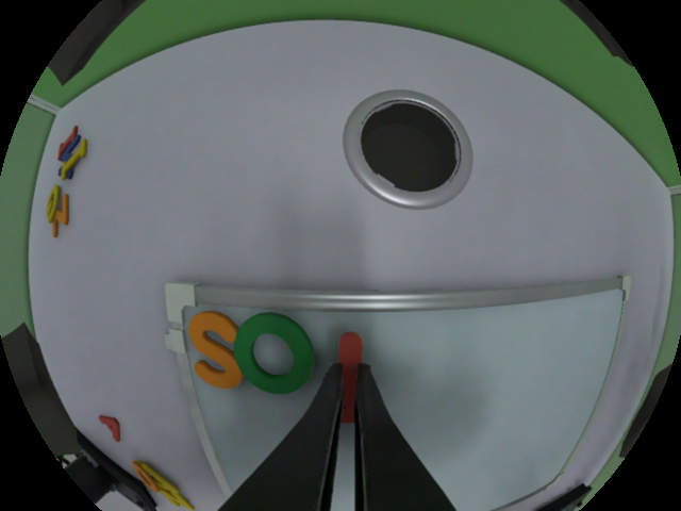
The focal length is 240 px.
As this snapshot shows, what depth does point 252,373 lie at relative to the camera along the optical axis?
4.07 inches

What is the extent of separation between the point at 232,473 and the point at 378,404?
0.151 m

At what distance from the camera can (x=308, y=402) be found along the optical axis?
107 mm

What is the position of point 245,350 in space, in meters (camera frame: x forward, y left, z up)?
(0.103, 0.046, -0.046)

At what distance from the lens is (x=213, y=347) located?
0.104 meters

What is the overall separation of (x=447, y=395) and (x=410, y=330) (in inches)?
1.85

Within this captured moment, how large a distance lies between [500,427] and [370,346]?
115 mm

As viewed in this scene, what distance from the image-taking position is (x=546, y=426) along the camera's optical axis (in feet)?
0.337

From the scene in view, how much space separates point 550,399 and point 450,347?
11.2 cm

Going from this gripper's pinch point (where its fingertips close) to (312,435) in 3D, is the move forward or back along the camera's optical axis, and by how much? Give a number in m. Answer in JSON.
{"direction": "back", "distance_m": 0.042}

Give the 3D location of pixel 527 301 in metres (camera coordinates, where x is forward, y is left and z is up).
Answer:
(0.101, -0.101, -0.025)

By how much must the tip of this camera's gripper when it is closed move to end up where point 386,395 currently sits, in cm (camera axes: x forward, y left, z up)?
(1.5, -1.9, -2.3)

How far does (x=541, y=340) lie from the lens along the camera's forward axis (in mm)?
103

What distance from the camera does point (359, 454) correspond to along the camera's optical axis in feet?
0.218

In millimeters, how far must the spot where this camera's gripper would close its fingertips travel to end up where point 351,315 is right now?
26

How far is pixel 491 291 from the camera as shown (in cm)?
10.2

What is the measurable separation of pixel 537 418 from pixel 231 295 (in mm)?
218

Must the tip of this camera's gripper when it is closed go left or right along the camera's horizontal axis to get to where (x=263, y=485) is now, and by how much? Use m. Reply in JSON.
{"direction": "left", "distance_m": 0.020}

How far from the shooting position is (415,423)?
0.106 metres

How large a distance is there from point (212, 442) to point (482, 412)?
0.173 metres

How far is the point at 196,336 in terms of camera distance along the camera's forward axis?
0.104 metres

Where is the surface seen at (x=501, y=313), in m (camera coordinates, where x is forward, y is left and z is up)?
(0.103, -0.084, -0.030)
